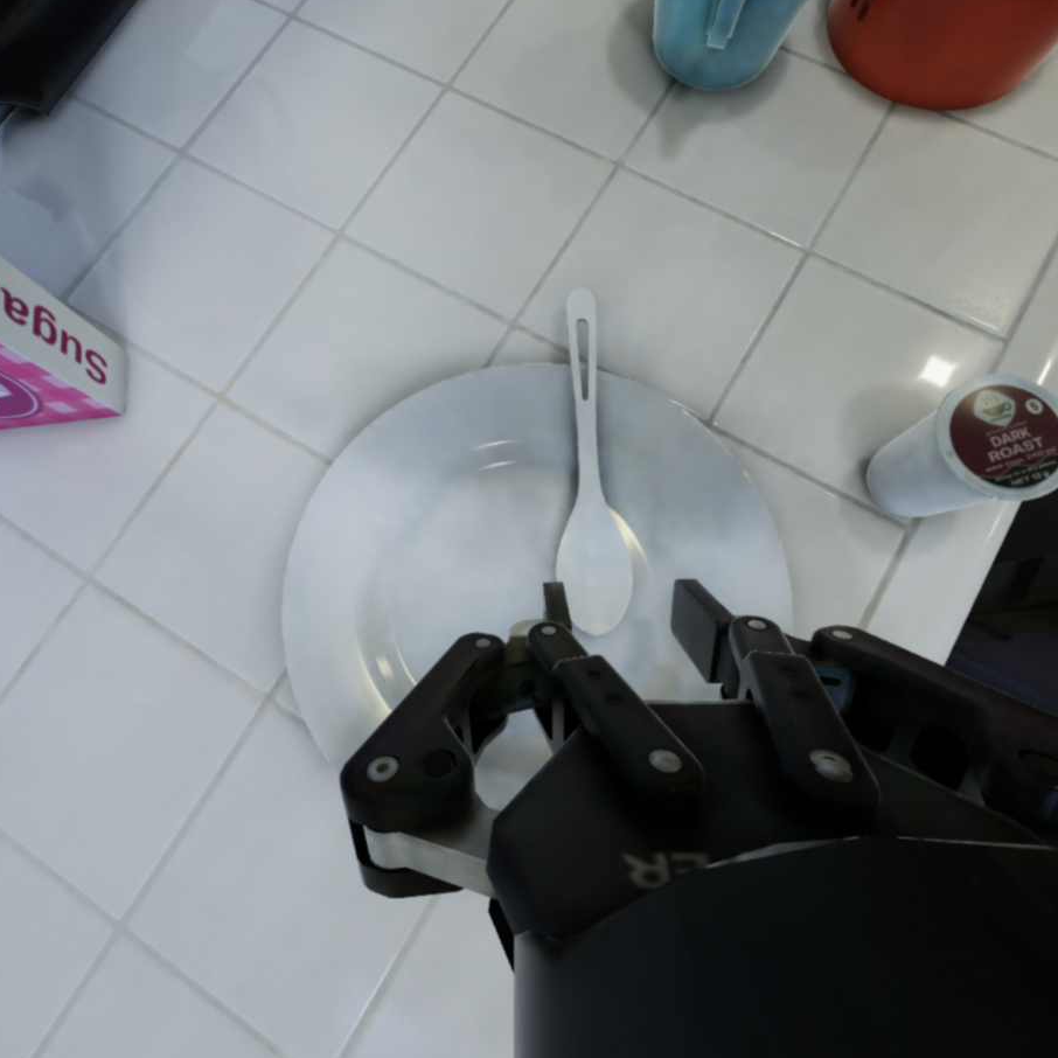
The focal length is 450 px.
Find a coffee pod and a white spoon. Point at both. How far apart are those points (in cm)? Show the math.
Coffee pod: pixel (1013, 416), depth ~ 16.6 cm
White spoon: pixel (600, 607), depth ~ 19.6 cm
Gap across the image ~ 16.4 cm
Depth gap = 19.6 - 16.6 = 3.0 cm
Distance = sqrt(gap across the image**2 + depth gap**2) = sqrt(16.4**2 + 3.0**2) = 16.7 cm
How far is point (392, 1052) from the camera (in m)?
0.18
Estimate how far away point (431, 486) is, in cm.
20.7
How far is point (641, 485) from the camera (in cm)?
20.0
